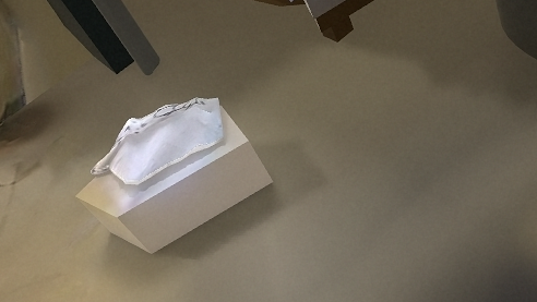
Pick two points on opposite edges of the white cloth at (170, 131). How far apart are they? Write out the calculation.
Real span ~ 25.0 cm
Edges: (91, 173), (219, 107)
Span in pixels = sqrt((219 - 91)**2 + (173 - 107)**2) = 144 px
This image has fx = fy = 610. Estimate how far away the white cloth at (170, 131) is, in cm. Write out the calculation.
Depth = focal length * real span / span in pixels = 610 * 25.0 / 144 = 105.9 cm
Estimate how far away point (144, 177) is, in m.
1.011
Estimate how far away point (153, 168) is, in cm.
101.3
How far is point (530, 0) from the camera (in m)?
0.910
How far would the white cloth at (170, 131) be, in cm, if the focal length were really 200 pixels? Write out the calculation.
Depth = focal length * real span / span in pixels = 200 * 25.0 / 144 = 34.7 cm
